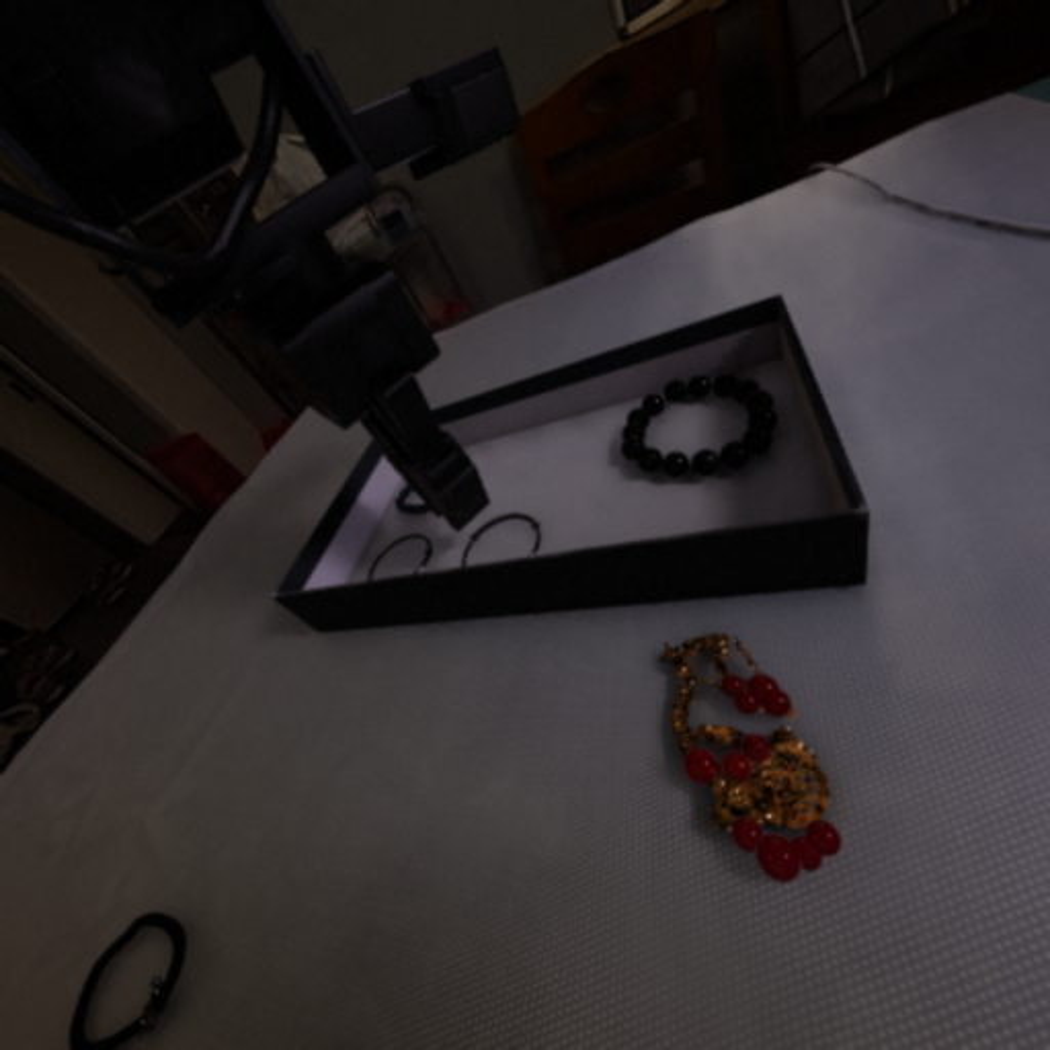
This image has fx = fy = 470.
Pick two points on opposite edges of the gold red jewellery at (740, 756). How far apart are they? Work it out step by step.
Physical span ≈ 3.9 cm
Edge pixels: (691, 780), (791, 732)
Apparent span = √((791 - 691)² + (780 - 732)²) = 111 px
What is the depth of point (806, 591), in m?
0.19
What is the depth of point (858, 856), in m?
0.14
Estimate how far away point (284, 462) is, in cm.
58.9
